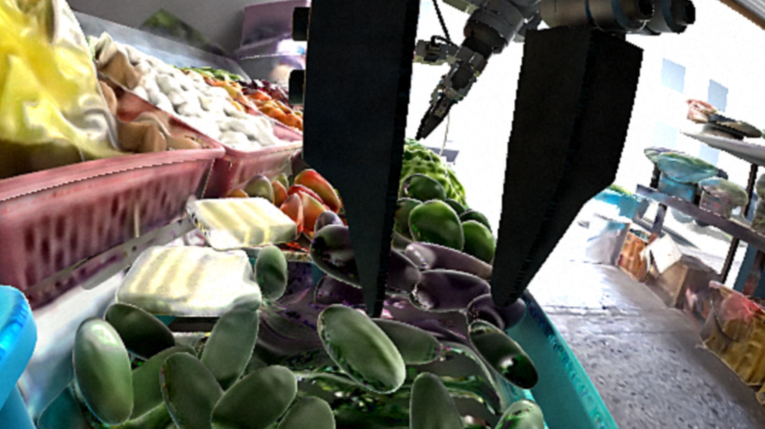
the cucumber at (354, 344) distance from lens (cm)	15.5
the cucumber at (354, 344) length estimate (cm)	5.3
